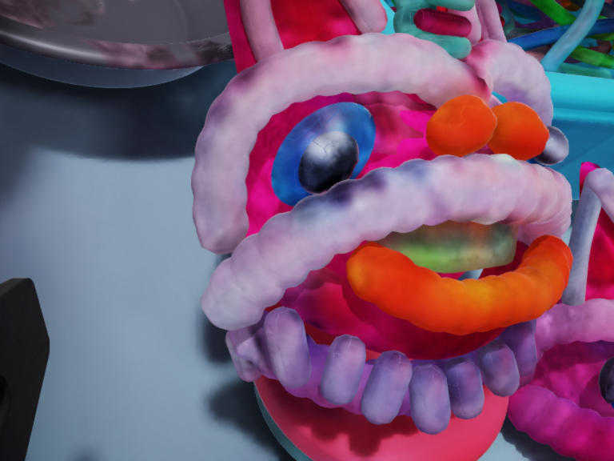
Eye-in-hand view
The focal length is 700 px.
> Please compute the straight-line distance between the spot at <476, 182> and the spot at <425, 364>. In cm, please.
around 3.9 centimetres
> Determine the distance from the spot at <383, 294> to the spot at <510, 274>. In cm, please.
around 3.2 centimetres
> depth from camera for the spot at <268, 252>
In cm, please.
around 12.8 centimetres
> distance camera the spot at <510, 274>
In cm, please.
around 14.3 centimetres
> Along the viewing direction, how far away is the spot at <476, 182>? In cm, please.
around 12.9 centimetres
